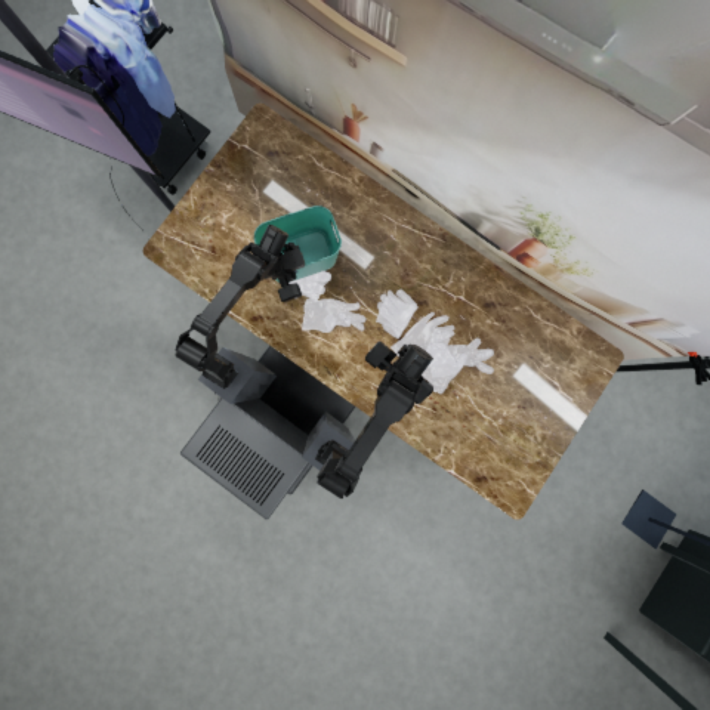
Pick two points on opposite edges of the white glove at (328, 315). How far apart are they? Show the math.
Real size ~ 20.4 cm
Opposite edges: (305, 315), (363, 315)
Size in pixels = 363 - 305 = 58 px
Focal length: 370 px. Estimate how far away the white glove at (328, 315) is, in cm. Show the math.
Distance from the camera = focal length * real size / size in pixels = 370 * 20.4 / 58 = 130.1 cm
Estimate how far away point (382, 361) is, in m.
0.945
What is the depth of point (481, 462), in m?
1.265
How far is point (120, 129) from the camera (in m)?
0.892
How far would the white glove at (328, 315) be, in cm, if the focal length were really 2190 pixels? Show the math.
Distance from the camera = focal length * real size / size in pixels = 2190 * 20.4 / 58 = 770.3 cm
